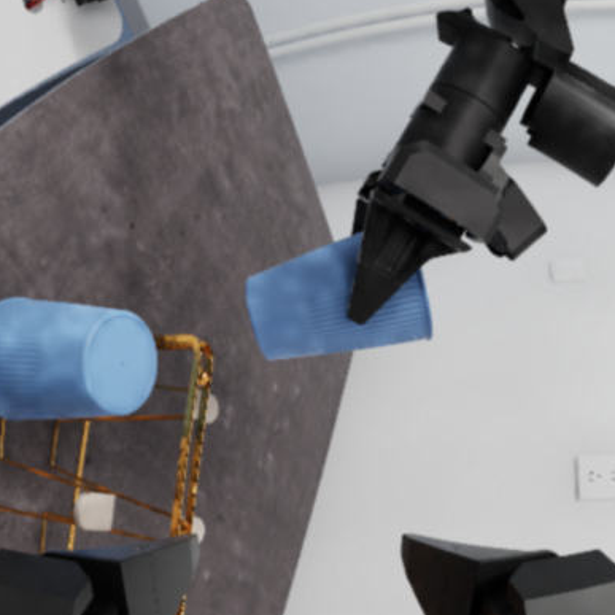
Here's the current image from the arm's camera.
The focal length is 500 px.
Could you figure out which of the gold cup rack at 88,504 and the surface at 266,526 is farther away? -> surface at 266,526
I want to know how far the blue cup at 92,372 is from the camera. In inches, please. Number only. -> 9.4
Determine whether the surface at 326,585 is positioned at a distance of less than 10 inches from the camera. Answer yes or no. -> no
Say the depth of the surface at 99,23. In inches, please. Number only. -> 17.1
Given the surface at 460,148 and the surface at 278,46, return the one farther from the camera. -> surface at 278,46
